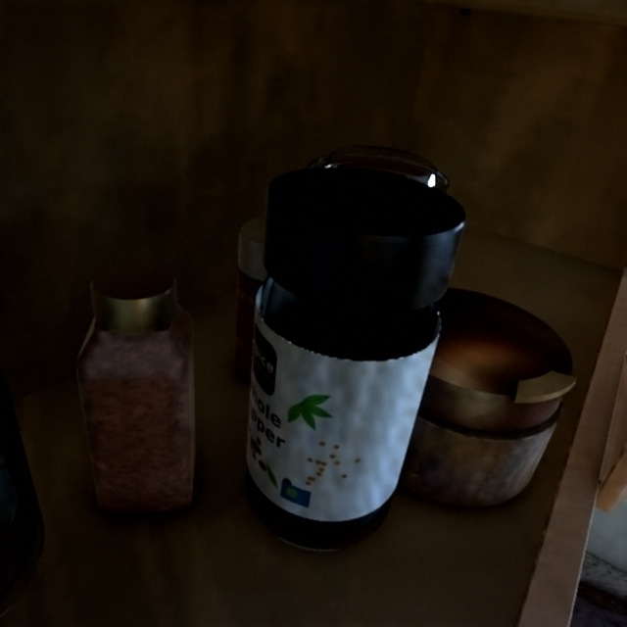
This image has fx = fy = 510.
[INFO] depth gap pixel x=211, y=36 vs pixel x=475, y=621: 10 centimetres
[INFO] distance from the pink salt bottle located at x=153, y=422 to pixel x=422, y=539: 14 centimetres
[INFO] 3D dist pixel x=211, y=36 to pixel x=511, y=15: 36 centimetres
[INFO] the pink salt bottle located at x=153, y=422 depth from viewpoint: 21 centimetres
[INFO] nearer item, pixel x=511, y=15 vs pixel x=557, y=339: pixel x=557, y=339
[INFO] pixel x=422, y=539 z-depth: 25 centimetres
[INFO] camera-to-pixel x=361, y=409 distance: 19 centimetres
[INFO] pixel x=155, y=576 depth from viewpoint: 22 centimetres
